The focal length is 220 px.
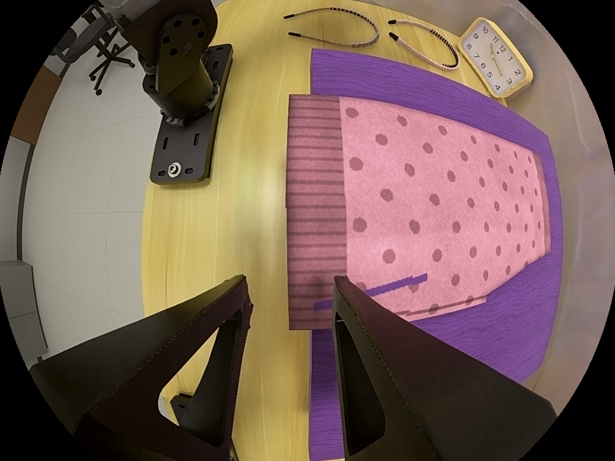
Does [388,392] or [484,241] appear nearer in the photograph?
[388,392]

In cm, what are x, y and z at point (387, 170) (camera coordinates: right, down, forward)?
(4.7, -3.6, 11.9)

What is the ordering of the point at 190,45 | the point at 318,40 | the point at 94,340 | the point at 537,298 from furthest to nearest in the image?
the point at 318,40
the point at 537,298
the point at 190,45
the point at 94,340

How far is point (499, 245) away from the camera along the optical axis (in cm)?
12.4

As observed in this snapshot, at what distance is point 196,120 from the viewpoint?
7.46 inches

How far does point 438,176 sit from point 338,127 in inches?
2.89

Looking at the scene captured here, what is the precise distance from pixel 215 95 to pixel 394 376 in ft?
0.832

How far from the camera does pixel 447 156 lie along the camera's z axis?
123mm

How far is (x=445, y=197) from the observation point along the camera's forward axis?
121mm

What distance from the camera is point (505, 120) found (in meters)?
0.143

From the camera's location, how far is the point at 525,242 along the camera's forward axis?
128 millimetres

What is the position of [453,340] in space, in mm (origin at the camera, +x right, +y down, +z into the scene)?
(116, 88, 128)

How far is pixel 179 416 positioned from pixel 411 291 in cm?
31.6

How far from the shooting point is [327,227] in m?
0.115

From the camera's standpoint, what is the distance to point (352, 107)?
0.120 meters

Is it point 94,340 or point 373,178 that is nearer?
point 94,340

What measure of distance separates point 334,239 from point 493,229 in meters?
0.132
